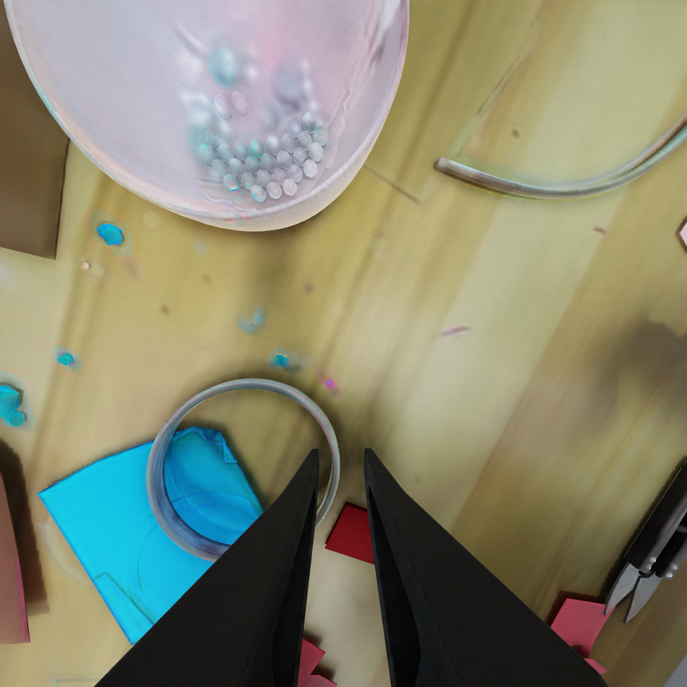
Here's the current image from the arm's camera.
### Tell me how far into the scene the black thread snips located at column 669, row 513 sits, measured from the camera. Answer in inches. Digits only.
4.2

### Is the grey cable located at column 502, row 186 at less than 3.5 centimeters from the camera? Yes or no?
No.

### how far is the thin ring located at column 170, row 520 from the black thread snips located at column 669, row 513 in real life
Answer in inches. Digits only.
9.9

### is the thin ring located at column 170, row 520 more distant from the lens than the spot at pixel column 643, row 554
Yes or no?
No.

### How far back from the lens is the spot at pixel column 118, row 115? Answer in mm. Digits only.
63

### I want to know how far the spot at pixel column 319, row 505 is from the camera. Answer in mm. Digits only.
99

